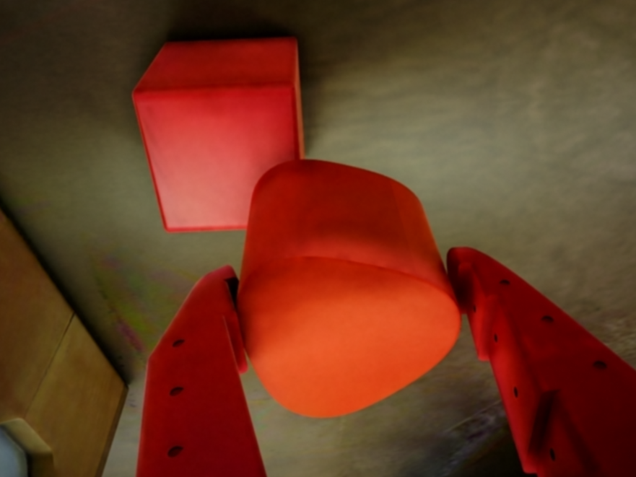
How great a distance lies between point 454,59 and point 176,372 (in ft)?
0.397

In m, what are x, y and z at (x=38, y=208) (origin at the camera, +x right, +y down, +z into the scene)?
(-0.090, -0.010, 0.185)

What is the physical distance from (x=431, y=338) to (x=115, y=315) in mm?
150

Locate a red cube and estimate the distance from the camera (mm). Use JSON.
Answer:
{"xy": [182, 107], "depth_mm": 126}

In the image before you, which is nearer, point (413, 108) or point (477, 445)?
point (413, 108)

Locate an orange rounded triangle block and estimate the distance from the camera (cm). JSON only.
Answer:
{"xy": [316, 322], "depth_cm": 9.3}

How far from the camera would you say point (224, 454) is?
6.6 cm

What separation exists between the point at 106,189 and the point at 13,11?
55mm

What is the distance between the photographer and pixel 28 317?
182mm

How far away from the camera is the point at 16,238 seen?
18.5 cm

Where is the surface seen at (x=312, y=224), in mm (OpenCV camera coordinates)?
(-1, -2, 94)

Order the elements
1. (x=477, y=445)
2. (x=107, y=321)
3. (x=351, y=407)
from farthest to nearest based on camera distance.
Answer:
(x=477, y=445) → (x=107, y=321) → (x=351, y=407)

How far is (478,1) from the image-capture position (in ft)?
0.496

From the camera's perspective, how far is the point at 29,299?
7.26 inches

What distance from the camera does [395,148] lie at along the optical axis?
175 millimetres

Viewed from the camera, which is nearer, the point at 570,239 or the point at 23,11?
the point at 23,11

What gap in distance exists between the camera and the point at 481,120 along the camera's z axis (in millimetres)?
171

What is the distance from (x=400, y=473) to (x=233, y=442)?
23.2 centimetres

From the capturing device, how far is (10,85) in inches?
6.36
